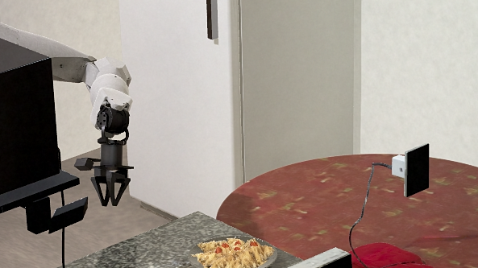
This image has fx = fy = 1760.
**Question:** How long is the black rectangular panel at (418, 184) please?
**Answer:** The length of the black rectangular panel at (418, 184) is about 0.12 m.

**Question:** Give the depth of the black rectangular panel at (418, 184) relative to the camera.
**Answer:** The camera sees the black rectangular panel at (418, 184) at a depth of 4.25 m.

